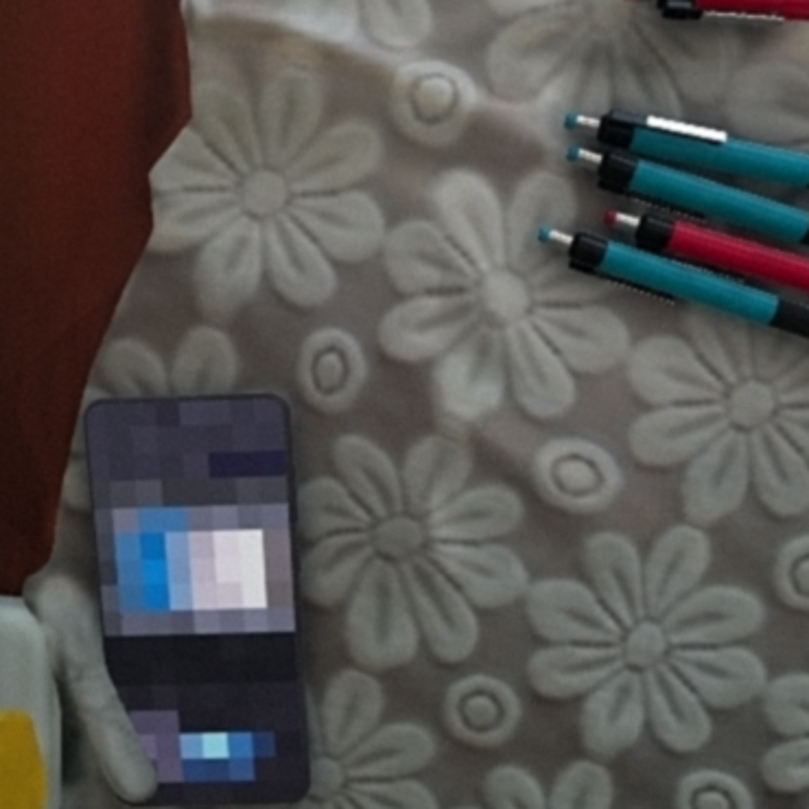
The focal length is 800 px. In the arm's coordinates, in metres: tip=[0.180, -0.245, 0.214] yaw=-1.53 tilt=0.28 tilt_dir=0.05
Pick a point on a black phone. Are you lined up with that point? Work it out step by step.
Black phone: at (217, 571)
Where the gripper would land: (449, 456)
Error right in the picture: about -0.088 m
Error up in the picture: about -0.043 m
Picture right, in the arm's axes = (cos(yaw), sin(yaw)) = (cos(-1.53), sin(-1.53)) = (0.041, -0.999)
Picture up, in the arm's axes = (-sin(yaw), cos(yaw)) = (0.999, 0.041)
Move = error right * picture right + error up * picture up = -0.088 * (0.041, -0.999) + (-0.043) * (0.999, 0.041) = (-0.047, 0.086) m
Target = tip + move = (0.180, -0.245) + (-0.047, 0.086) = (0.133, -0.159) m
Distance to move = sqrt((-0.047)^2 + 0.086^2) = 0.098 m
Lined up (within 0.02 m)? 0.098 >= 0.02, so no
